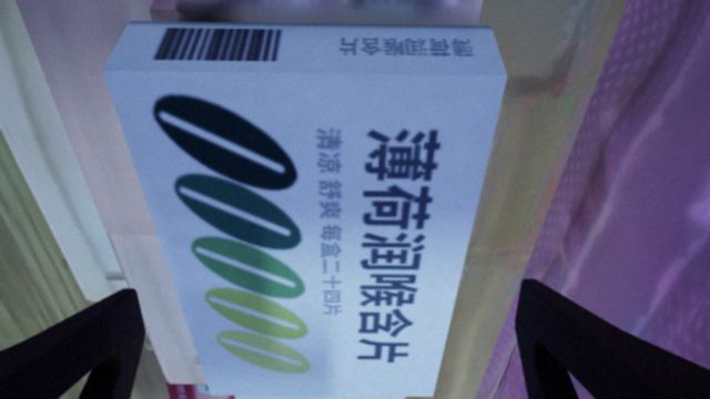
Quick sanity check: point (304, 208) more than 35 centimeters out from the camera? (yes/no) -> no
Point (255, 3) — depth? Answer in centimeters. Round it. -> approximately 12 centimeters
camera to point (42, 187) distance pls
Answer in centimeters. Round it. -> approximately 33 centimeters
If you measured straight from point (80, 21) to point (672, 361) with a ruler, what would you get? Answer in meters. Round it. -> approximately 0.19 meters
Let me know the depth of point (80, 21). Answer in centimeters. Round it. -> approximately 19 centimeters
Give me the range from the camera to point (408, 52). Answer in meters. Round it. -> approximately 0.12 meters
